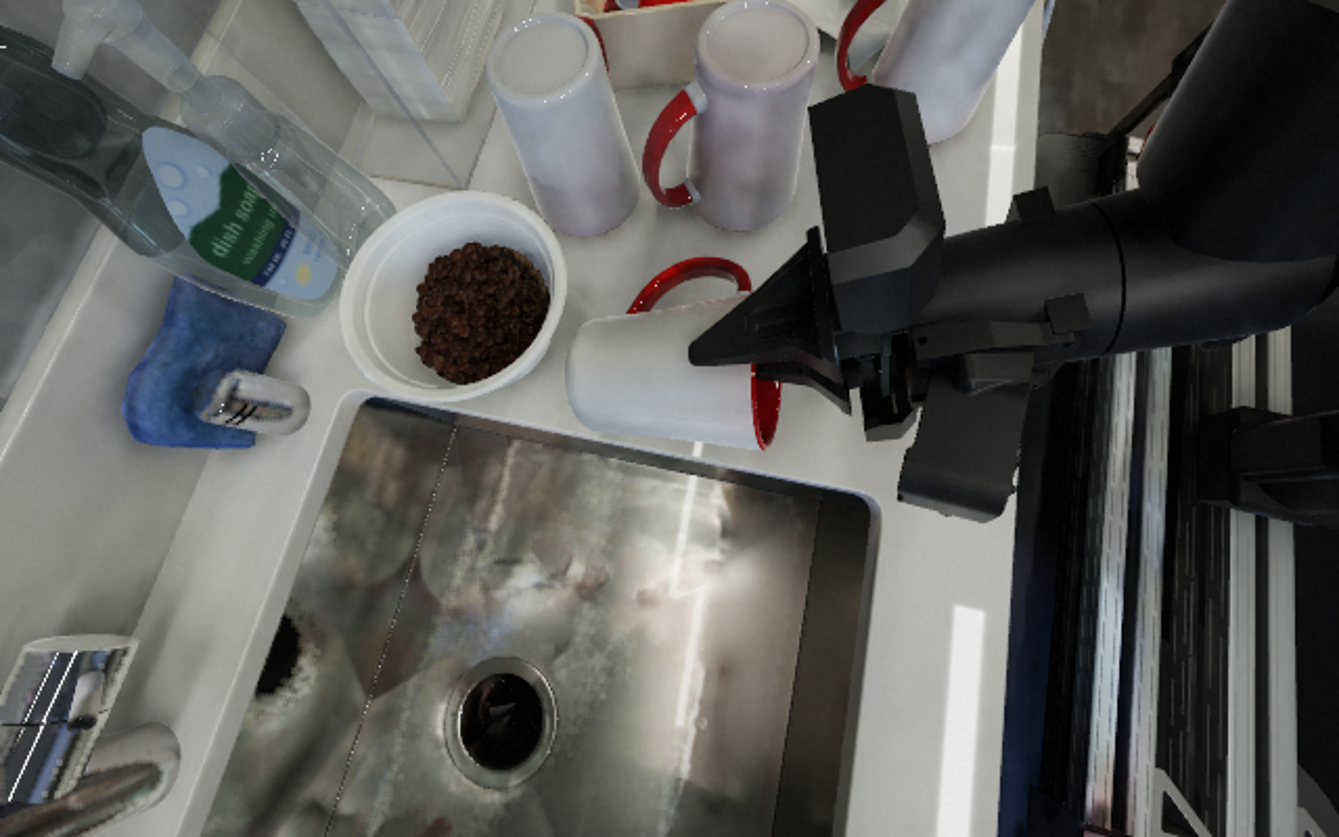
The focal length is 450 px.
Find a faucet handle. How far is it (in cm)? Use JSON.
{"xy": [97, 672], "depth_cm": 25.3}
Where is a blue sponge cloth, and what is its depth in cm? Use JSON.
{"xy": [170, 371], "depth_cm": 29.8}
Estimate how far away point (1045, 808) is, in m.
0.288
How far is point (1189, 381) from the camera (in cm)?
34.3
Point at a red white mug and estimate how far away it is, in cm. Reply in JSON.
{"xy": [630, 354], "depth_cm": 24.6}
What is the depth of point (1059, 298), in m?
0.151
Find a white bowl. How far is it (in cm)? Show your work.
Location: (419, 229)
Edge pixels: (341, 296), (564, 296)
Size in the image = 564 - 341 = 223 px
Physical size ~ 15.5 cm
Depth = focal length * physical size / size in the image = 450 * 15.5 / 223 = 31.3 cm
